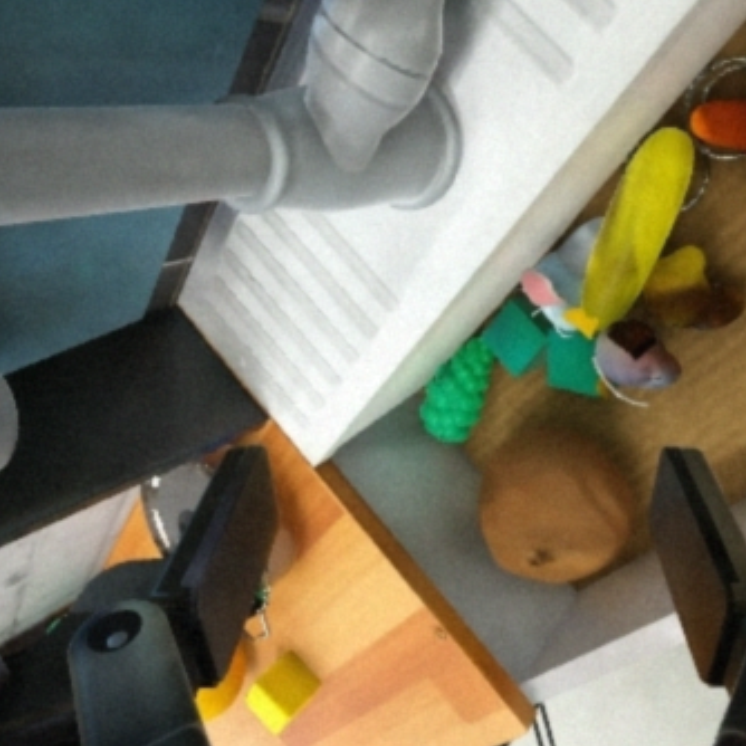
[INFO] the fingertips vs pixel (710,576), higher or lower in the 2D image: higher
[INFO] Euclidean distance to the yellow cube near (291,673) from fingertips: 31.1 centimetres
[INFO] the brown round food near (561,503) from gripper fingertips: 17.4 centimetres
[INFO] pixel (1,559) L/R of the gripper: left
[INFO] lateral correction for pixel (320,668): left
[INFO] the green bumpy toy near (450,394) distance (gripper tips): 21.6 centimetres
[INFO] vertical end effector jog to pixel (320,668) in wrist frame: down 26.3 centimetres
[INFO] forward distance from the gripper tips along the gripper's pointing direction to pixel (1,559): 14.6 centimetres
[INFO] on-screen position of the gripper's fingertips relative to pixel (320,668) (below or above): above
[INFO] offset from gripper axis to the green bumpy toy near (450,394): left 0.9 centimetres, down 10.6 centimetres
